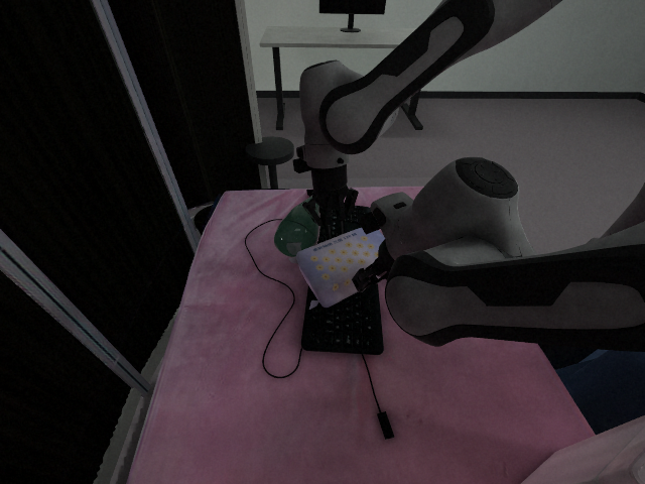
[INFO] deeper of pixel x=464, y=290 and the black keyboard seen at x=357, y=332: The black keyboard seen at x=357, y=332.
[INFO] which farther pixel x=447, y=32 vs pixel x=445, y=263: Pixel x=447, y=32.
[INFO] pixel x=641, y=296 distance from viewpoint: 6 inches.
